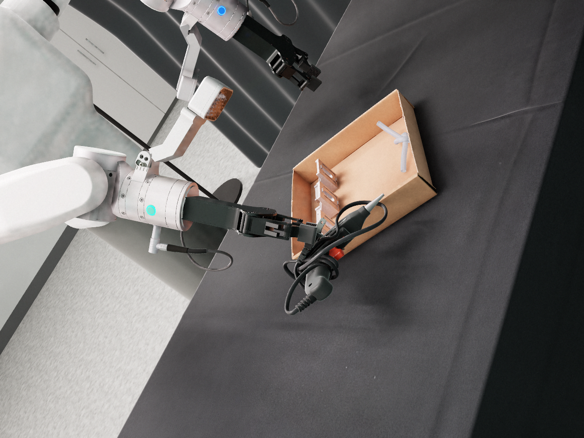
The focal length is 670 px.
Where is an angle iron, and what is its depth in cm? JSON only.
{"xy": [324, 172], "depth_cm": 95.3}
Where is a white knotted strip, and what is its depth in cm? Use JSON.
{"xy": [404, 136], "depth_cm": 87.9}
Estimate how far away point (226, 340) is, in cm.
94.1
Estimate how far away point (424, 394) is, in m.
0.638
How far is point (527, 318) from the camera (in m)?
0.645
